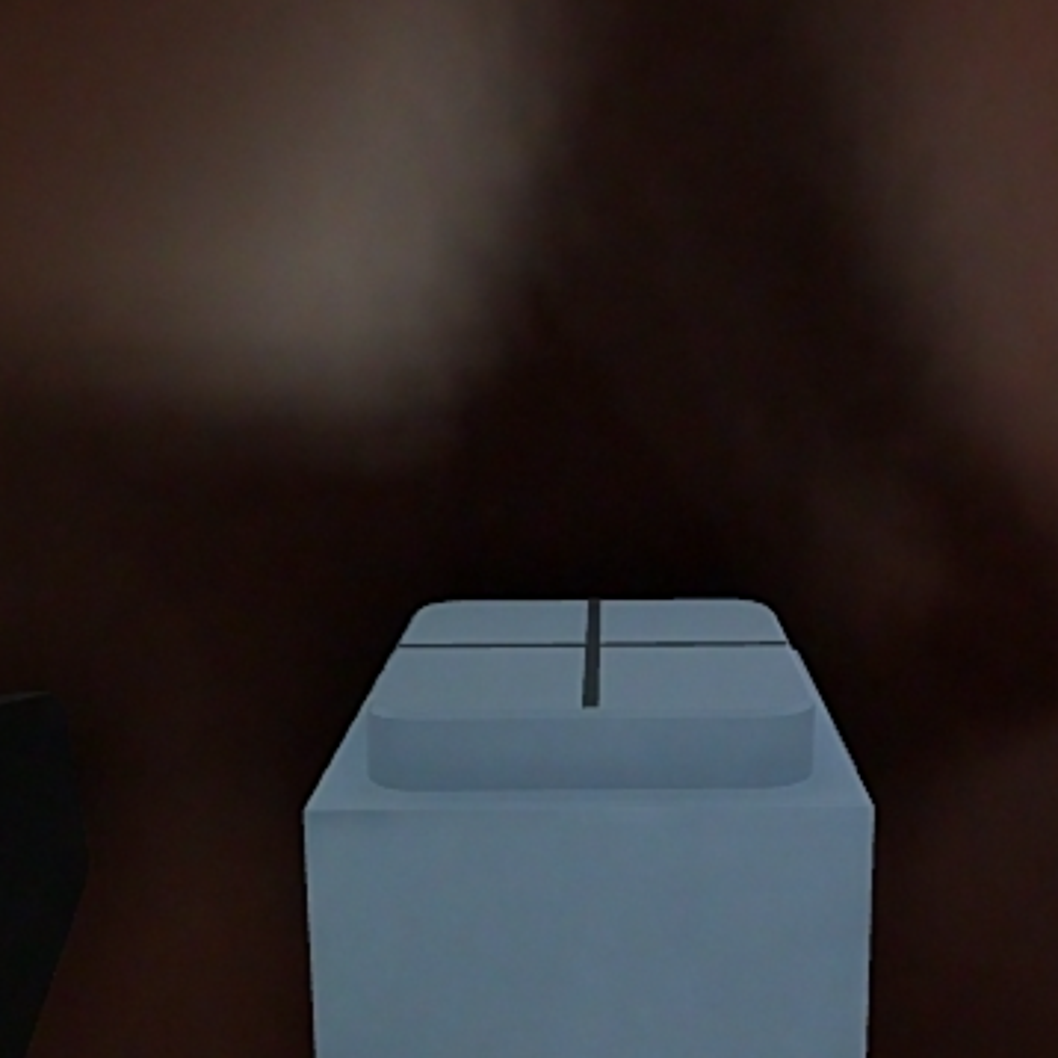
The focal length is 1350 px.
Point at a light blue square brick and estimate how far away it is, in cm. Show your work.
Pixel: (595, 781)
Edges: (304, 862), (871, 855)
Apparent size = √((871 − 304)² + (862 − 855)²) = 567 px
Real size ≈ 3.2 cm
Distance = focal length × real size ÷ apparent size = 1350 × 3.2 ÷ 567 = 7.6 cm
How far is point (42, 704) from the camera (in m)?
0.086
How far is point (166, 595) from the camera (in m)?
0.105
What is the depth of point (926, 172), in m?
0.100
